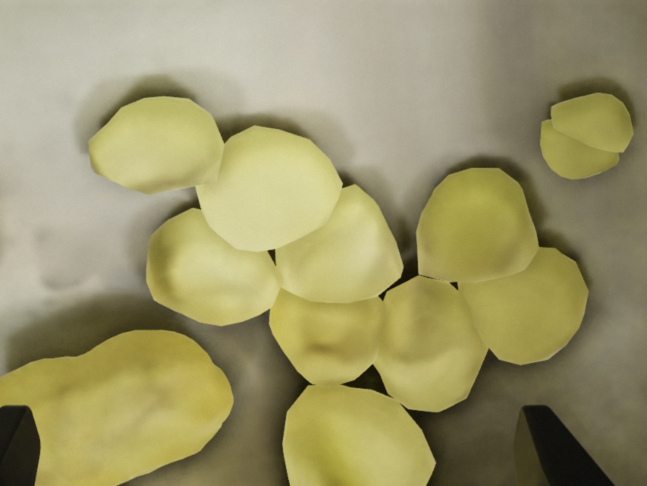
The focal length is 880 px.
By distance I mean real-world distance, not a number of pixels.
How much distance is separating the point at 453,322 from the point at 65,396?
0.10 m

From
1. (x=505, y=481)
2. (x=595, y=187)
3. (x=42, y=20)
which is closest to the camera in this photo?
(x=42, y=20)

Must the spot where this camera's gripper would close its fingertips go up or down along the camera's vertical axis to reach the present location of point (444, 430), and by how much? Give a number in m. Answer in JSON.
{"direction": "down", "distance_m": 0.024}

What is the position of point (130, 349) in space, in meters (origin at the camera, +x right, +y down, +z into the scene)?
(-0.049, 0.027, 0.222)

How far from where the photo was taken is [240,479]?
248mm

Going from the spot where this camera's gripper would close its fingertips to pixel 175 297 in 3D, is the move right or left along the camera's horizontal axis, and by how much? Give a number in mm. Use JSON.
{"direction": "left", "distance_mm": 29}

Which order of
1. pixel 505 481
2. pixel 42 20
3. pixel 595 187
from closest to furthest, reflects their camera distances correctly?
pixel 42 20
pixel 595 187
pixel 505 481

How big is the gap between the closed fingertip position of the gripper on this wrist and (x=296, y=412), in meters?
0.10

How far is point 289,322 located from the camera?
0.23m

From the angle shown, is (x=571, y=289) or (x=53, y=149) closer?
(x=53, y=149)

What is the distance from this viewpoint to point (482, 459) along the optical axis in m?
0.24

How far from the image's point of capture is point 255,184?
0.20 meters

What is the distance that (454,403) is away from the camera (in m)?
0.25

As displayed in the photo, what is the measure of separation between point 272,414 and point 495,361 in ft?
0.21

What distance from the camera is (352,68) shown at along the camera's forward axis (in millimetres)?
204

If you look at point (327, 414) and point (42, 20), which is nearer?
point (42, 20)

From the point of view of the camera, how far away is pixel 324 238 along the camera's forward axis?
8.45 inches

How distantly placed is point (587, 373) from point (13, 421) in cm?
16.3

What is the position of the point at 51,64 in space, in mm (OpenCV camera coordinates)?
(-59, -39, 192)

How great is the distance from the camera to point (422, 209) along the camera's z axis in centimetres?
23.3

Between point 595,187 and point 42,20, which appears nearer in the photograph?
point 42,20

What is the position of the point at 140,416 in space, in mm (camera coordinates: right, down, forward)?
(-46, 43, 221)

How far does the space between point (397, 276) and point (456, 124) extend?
0.141ft

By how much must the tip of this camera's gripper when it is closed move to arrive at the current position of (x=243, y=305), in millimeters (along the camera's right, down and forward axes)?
(-13, -13, 82)

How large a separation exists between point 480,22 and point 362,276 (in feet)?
0.23

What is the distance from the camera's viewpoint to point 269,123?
0.21 meters

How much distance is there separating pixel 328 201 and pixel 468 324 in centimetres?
5.6
